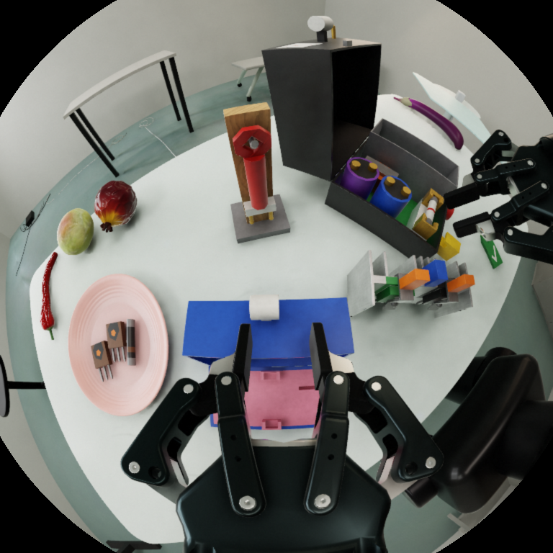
Query: The side table located at (160, 57) and the dark grey box located at (343, 101): which is further from the camera?
Result: The side table.
Query: Taking depth into account, what's the distance between the side table located at (160, 57) and pixel (416, 266) (centimetres)?
Result: 180 cm.
Query: What distance separates pixel (416, 266) from the camera (centimetres)?
Result: 20 cm.
Query: In this photo, does pixel (479, 151) lie less than 7.2 cm from the point the shot was taken from? Yes or no?
Result: No.
Query: What's the depth to pixel (171, 378) (centimetres)?
Result: 23 cm.
Query: What distance is pixel (143, 358) from the camera at (centimetres)?
Result: 23 cm.
